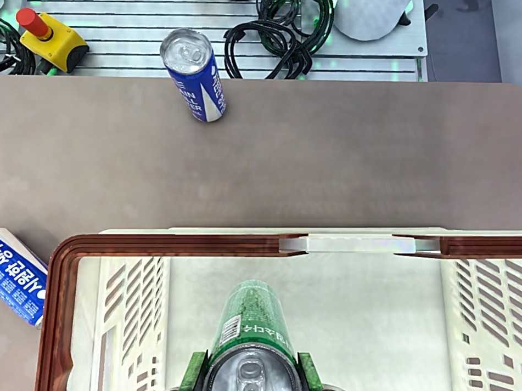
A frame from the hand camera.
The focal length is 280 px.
| the cream shopping basket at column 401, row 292 forward offset from the gripper tips along the gripper's pointing direction | 0.202 m |
| required lateral move for the cream shopping basket | right |
